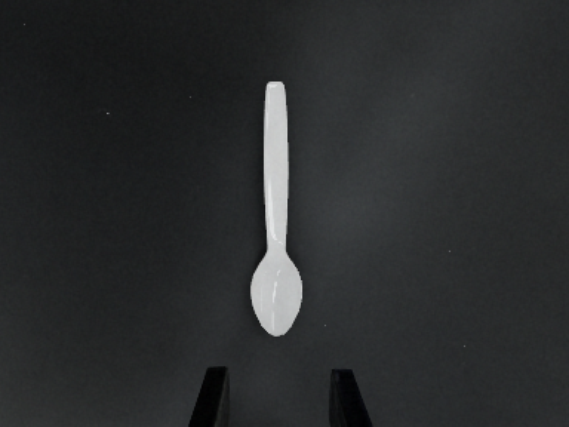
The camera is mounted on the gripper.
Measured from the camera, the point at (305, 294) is 16.8cm away.
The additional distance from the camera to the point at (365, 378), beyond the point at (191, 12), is 7.1cm.
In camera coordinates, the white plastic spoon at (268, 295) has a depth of 16.3cm.
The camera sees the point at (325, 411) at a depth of 19.9cm.
